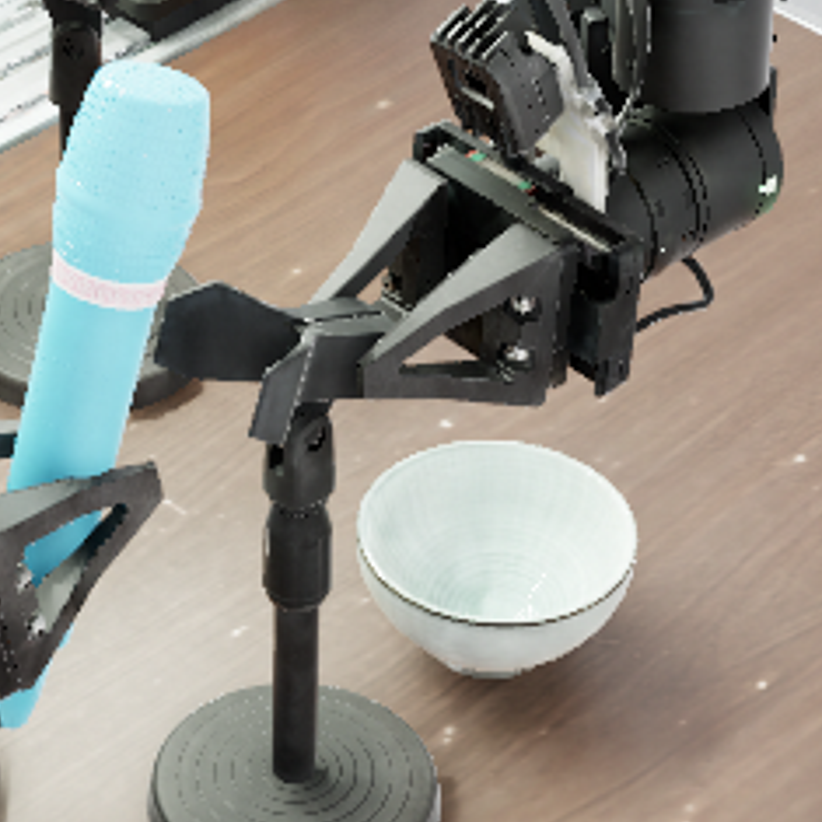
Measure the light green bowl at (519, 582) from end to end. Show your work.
Physical size: about 10.6 cm
Endpoints: (361, 559), (635, 559)
Size in pixels = 635 - 361 = 274 px
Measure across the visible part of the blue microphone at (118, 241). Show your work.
Physical size: about 13.6 cm
Endpoints: (82, 474), (147, 63)
Size in pixels = sqrt((147 - 82)^2 + (474 - 63)^2) = 416 px
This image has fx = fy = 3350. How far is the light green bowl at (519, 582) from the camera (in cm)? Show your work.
Distance from the camera = focal length * physical size / size in pixels = 3350 * 10.6 / 274 = 129.6 cm
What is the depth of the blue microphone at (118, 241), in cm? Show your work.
Distance from the camera = focal length * physical size / size in pixels = 3350 * 13.6 / 416 = 109.5 cm
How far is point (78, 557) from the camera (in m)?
1.094
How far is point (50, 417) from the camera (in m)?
1.072
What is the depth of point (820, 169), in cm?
160.2
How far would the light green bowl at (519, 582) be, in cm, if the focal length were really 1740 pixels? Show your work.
Distance from the camera = focal length * physical size / size in pixels = 1740 * 10.6 / 274 = 67.3 cm
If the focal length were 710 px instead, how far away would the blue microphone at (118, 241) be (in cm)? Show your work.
Distance from the camera = focal length * physical size / size in pixels = 710 * 13.6 / 416 = 23.2 cm
